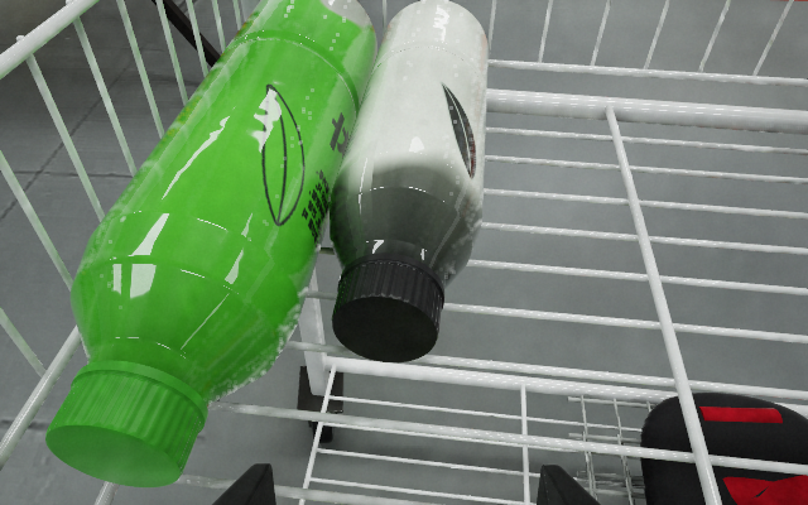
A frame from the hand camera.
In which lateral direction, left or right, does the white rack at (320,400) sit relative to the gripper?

Left

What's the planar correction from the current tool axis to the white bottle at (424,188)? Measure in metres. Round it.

0.01 metres right and 0.03 metres up

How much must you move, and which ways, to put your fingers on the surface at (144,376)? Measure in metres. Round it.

0.06 metres left, 0.00 metres up and 0.03 metres forward

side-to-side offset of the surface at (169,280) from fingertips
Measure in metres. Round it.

0.06 metres left

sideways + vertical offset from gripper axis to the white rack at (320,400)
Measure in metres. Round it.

0.08 metres left and 0.26 metres down

